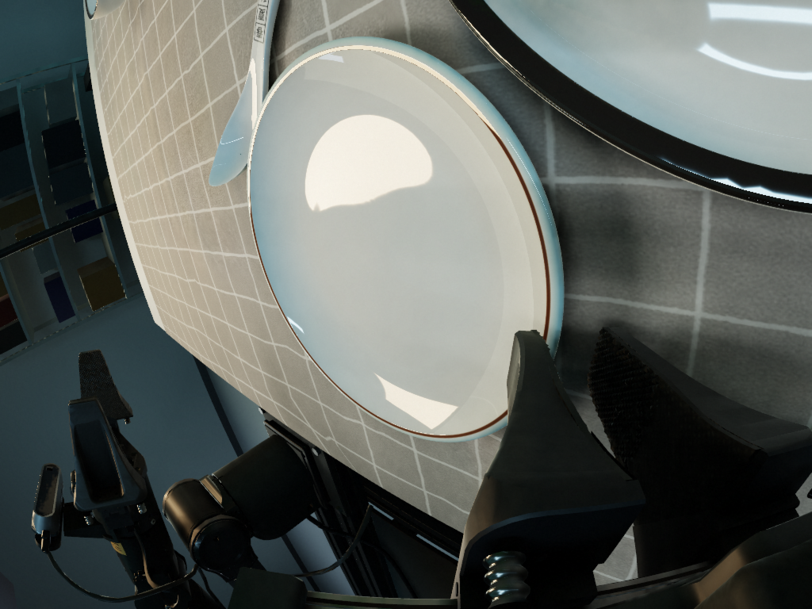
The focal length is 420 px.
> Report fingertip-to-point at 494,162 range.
0.06 m
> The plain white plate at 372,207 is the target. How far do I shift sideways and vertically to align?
0.07 m left, 0.02 m up
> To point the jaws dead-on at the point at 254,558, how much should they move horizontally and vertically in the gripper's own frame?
0.20 m left, 0.31 m down
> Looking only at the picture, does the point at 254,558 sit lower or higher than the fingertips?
Lower
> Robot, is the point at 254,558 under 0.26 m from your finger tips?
Nope
